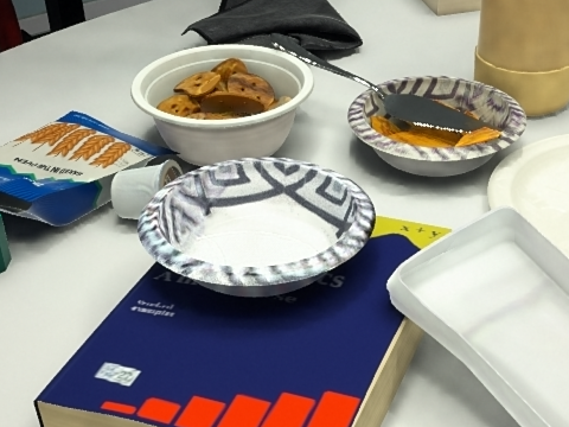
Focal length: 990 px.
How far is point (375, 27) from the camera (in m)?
1.079
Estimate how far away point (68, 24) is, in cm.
231.4
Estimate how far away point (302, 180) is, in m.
0.690
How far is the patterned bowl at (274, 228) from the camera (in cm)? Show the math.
Real size ≈ 15.1 cm
Edge pixels: (137, 227), (374, 227)
Size in the image = 374 − 137 = 237 px
Distance = focal length × real size / size in the image = 990 × 15.1 / 237 = 63.1 cm
